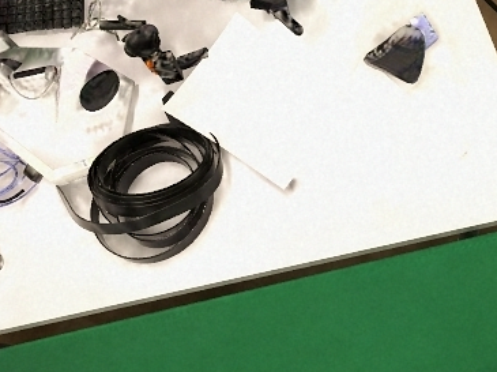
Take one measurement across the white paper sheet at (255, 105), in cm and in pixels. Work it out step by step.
Physical size ≈ 20.2 cm
Edge pixels: (223, 147), (293, 58)
Size in the image = √((293 - 223)² + (147 - 58)²) = 113 px
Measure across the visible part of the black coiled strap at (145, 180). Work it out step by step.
Physical size ≈ 21.5 cm
Edge pixels: (114, 140), (193, 241)
Size in the image = √((193 - 114)² + (241 - 140)²) = 128 px
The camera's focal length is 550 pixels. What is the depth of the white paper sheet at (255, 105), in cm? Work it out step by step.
Distance = focal length · physical size / size in the image = 550 · 20.2 / 113 = 98.3 cm
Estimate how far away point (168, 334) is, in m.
0.80
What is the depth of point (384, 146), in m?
0.90
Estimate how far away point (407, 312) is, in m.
0.76
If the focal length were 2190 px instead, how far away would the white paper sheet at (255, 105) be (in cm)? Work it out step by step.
Distance = focal length · physical size / size in the image = 2190 · 20.2 / 113 = 391.5 cm
